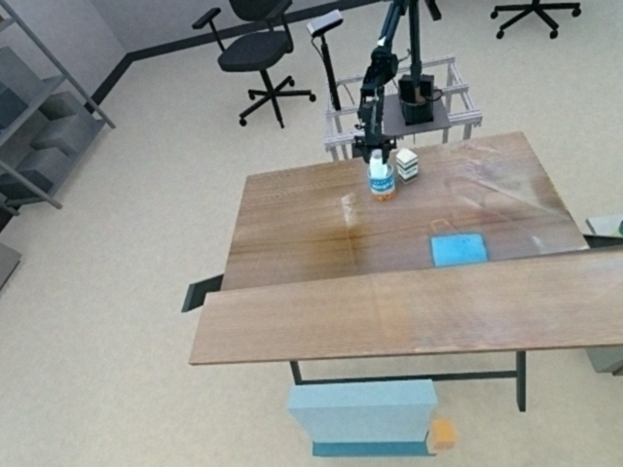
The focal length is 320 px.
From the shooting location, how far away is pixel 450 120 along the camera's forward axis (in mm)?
964

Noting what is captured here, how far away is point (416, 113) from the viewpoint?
37.24 inches

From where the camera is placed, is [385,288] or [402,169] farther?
[402,169]

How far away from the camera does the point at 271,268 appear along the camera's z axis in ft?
2.668

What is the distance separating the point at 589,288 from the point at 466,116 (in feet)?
2.139

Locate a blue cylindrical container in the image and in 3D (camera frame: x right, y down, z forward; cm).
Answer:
(385, 184), at (18.9, -12.4, 79.5)

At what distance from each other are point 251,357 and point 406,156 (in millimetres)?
582

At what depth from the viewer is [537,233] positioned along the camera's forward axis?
67.2 cm

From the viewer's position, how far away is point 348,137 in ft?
3.443

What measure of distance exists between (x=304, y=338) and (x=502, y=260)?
38.8 centimetres

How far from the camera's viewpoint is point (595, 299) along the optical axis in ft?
1.572

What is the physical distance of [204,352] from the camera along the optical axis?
0.615m

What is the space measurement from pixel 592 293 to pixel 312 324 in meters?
0.469

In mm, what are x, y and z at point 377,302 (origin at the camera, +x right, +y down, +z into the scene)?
(122, 126, 578)

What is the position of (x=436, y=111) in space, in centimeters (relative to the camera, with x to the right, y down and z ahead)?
(40.2, -39.1, 99.6)

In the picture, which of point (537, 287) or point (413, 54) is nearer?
point (537, 287)

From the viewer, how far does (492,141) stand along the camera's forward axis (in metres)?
0.864

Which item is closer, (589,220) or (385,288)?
(385,288)
